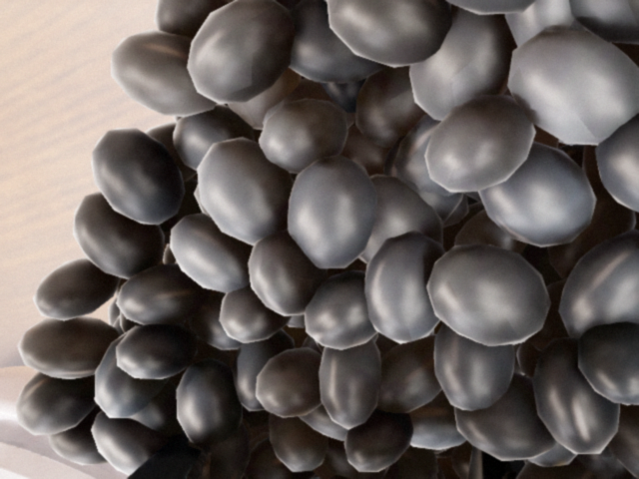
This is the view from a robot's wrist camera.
Judging by depth only, is the point at <80, 336> nearer to the viewer than the point at <572, 347>? True or false?
Answer:
false
Estimate the camera's range to the point at <209, 372>. [centimetres] Digits only.
Answer:
8.2
Which one is closer to the lens, the point at <473, 409> or the point at <145, 398>, in this image?
Answer:
point at <473, 409>
